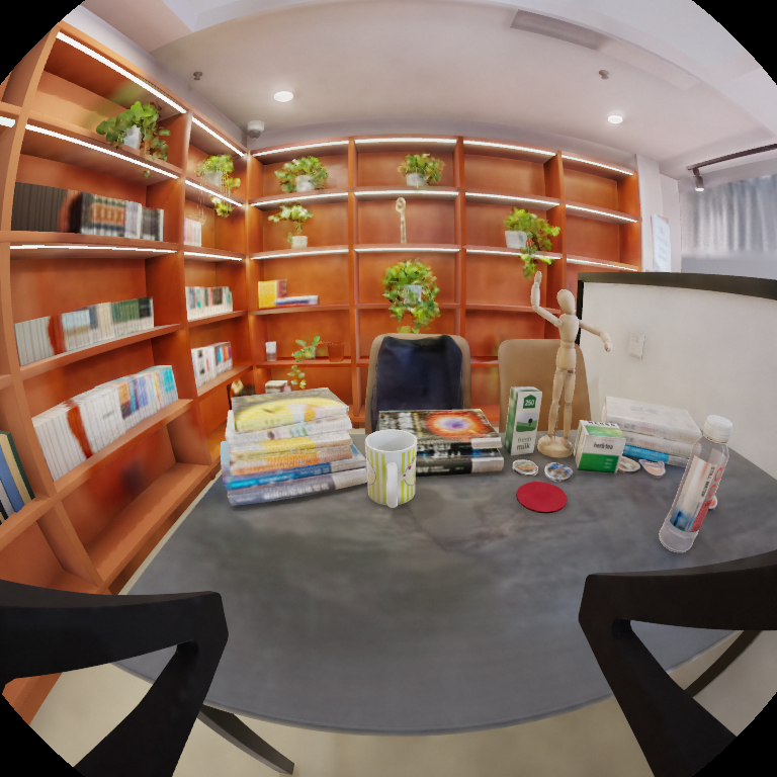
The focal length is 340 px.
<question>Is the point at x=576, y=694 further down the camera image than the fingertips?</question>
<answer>Yes</answer>
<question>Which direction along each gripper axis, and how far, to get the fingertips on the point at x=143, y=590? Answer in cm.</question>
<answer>Left by 30.7 cm, down by 17.6 cm, forward by 24.0 cm</answer>
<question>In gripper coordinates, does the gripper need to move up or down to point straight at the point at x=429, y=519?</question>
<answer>Down</answer>
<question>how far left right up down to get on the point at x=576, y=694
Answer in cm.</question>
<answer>Right by 16.5 cm, down by 21.1 cm</answer>
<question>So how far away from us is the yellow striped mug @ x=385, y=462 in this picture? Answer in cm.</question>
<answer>~47.6 cm</answer>
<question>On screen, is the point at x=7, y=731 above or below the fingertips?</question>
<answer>Below</answer>
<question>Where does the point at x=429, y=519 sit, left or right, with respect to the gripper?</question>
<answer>Right</answer>
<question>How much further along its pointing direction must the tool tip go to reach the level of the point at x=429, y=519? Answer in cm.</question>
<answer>~40.9 cm</answer>
